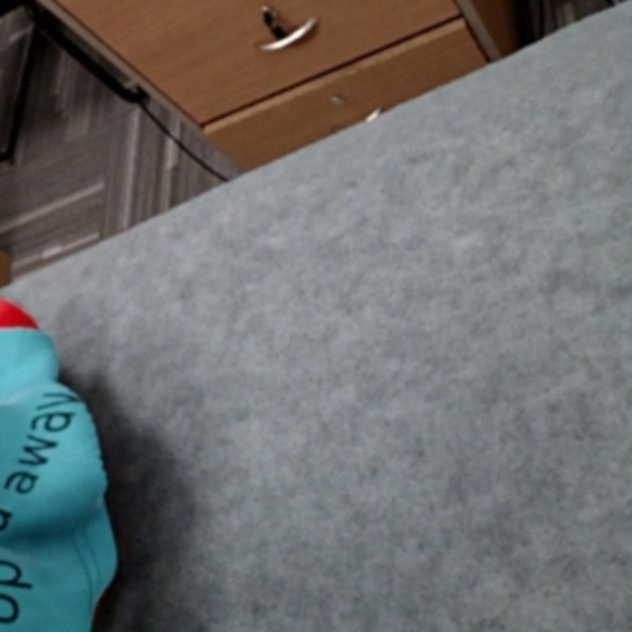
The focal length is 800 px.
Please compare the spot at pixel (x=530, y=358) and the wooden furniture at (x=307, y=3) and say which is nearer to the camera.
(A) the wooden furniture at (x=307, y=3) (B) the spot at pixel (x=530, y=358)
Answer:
B
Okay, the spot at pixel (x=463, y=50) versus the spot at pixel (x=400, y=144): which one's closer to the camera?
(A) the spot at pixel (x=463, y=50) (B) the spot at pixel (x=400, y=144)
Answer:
B
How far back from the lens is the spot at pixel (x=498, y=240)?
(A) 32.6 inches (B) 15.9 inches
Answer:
B
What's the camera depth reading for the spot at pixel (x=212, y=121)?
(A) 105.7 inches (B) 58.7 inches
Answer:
B
